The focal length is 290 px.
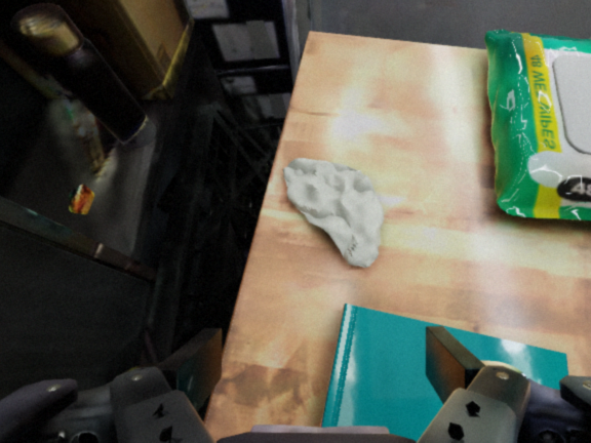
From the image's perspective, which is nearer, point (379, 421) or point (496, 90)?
point (379, 421)

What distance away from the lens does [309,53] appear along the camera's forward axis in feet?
1.182

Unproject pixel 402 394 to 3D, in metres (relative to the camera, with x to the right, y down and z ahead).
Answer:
(0.072, 0.115, 0.187)

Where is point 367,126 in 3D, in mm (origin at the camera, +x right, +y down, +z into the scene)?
(80, -102, 308)

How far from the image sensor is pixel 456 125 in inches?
11.71

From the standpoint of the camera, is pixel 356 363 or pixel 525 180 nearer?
pixel 356 363

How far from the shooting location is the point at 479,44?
103.1 centimetres

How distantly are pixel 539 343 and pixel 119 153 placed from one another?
717 millimetres

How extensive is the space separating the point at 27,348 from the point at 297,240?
1.100 feet

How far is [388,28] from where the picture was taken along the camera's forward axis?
1.116m

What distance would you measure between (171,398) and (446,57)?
1.380ft

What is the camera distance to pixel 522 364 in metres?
0.184

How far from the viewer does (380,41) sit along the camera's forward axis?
360 millimetres

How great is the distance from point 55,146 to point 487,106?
2.526ft

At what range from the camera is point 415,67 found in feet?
1.105

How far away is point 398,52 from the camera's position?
349 mm
